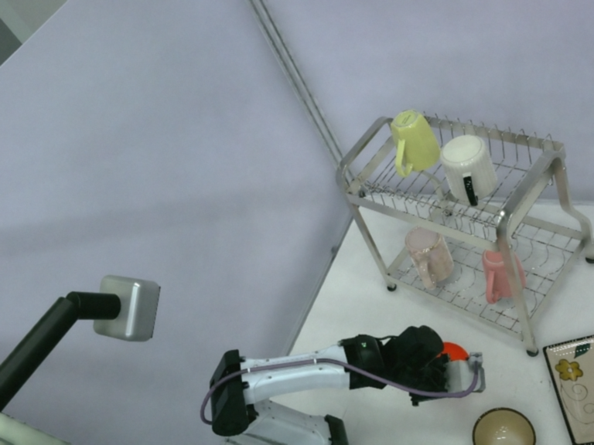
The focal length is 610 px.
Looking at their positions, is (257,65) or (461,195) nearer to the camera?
(461,195)

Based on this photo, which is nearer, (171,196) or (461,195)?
(461,195)

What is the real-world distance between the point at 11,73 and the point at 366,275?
973 mm

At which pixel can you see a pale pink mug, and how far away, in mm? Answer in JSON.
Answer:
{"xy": [429, 257], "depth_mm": 1371}

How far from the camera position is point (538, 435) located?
1.17m

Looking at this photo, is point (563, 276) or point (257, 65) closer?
point (563, 276)

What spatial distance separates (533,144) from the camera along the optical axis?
1180mm

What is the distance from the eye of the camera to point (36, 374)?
1057 mm

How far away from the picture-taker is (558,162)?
3.577ft

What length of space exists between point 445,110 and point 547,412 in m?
0.72

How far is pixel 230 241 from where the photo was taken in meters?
1.44

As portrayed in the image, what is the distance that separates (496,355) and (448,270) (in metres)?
0.22

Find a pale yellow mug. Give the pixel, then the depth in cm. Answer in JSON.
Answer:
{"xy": [407, 134], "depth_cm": 121.9}

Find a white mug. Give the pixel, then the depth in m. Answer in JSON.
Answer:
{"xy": [472, 175], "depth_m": 1.115}

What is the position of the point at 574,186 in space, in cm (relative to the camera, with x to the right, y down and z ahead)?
(68.1, -8.8, 149.9)

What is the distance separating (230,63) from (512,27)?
2.012 ft

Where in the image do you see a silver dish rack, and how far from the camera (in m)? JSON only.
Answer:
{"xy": [520, 198], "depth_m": 1.020}

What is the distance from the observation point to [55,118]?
1.05 m

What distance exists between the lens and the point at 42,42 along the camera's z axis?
1.03 metres

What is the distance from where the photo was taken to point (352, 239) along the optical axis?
1.72 m

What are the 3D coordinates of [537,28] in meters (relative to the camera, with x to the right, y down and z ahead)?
(0.476, -0.386, 1.209)
